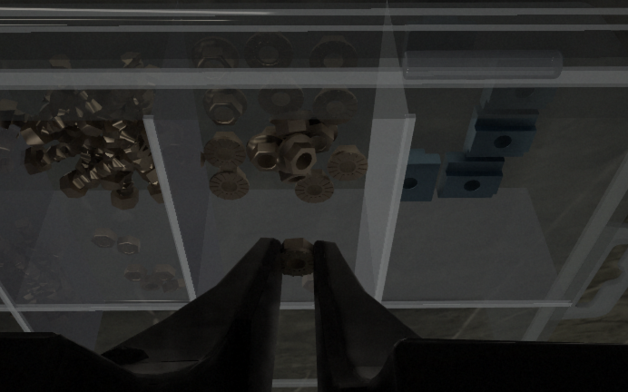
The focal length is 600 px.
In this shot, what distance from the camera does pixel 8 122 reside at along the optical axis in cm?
14.8

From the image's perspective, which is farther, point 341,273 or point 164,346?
point 341,273

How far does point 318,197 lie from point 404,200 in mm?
25

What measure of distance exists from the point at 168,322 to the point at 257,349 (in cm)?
1.9

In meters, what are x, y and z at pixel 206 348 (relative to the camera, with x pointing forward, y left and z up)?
(0.079, 0.014, -0.020)

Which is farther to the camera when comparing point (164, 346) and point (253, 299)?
point (253, 299)

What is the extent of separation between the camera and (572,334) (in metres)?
0.259

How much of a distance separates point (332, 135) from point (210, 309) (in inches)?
2.98

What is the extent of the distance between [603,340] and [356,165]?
0.544 feet

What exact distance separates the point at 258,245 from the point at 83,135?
0.057 m

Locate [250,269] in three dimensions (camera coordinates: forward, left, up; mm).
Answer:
(118, 12, -14)

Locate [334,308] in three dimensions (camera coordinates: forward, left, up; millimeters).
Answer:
(96, -3, -18)

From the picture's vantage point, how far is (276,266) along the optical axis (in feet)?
0.436

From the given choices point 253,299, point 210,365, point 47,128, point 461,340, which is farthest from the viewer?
point 47,128

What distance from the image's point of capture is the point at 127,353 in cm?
7.8

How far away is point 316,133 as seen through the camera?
0.158 m

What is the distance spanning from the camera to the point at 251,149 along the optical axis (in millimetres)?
159

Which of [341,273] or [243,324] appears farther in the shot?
[341,273]

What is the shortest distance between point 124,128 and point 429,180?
0.083 meters

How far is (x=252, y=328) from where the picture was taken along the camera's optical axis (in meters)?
0.095

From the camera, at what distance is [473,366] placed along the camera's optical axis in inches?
1.35

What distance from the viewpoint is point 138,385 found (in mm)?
49

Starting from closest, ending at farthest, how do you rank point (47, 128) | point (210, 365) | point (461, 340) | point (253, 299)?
1. point (461, 340)
2. point (210, 365)
3. point (253, 299)
4. point (47, 128)
